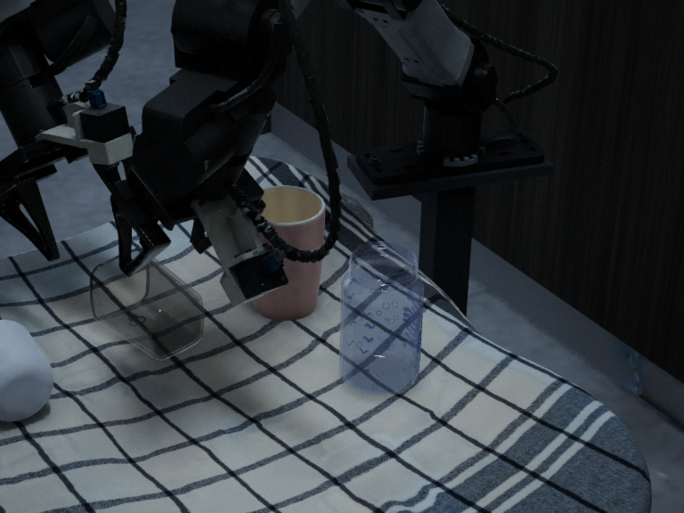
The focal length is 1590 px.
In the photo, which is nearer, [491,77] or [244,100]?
[244,100]

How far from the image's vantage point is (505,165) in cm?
172.0

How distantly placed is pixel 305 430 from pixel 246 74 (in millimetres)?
313

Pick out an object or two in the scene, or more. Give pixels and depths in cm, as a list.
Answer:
- grey clear square cup (173, 312): 138.9 cm
- clear blue plastic bottle (385, 268): 137.8 cm

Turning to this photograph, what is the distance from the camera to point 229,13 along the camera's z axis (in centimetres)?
118.0

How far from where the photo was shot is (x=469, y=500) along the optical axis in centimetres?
125.5

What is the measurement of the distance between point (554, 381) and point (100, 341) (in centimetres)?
40.7

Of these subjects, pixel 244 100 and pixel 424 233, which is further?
pixel 424 233

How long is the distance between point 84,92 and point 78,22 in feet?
0.220

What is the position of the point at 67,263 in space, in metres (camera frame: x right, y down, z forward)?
(-0.267, 0.007, 1.545)

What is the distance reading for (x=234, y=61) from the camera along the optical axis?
47.28 inches

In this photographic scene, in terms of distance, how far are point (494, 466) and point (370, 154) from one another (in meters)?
0.524

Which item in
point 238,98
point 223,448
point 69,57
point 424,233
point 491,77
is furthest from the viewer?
point 424,233

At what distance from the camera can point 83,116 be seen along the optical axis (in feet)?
4.416

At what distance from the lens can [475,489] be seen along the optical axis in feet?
4.153

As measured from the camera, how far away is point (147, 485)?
1.263 meters

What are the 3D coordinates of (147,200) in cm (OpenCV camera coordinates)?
(-15.7, -4.5, 127.6)

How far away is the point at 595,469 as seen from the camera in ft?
4.227
